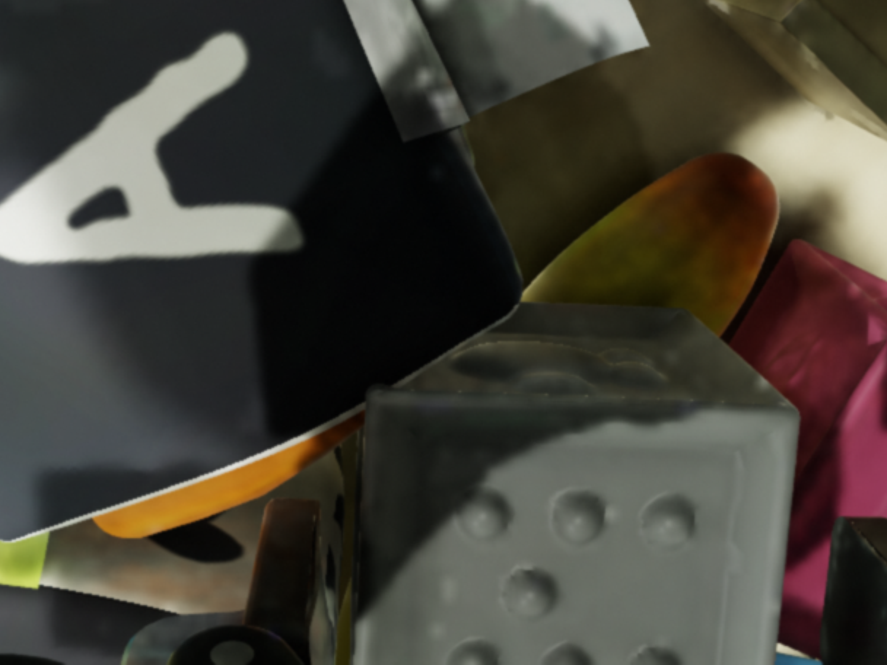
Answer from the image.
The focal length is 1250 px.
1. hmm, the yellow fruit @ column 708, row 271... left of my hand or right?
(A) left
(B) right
B
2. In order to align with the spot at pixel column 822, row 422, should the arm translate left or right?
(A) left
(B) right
B
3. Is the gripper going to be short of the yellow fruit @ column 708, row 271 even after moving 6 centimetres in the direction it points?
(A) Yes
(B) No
B
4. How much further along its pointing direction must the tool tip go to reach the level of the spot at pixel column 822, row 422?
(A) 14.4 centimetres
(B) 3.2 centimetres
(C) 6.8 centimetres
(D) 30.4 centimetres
B
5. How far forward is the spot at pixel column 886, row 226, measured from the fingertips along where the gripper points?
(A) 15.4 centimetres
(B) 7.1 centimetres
B
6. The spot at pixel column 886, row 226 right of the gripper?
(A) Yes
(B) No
A
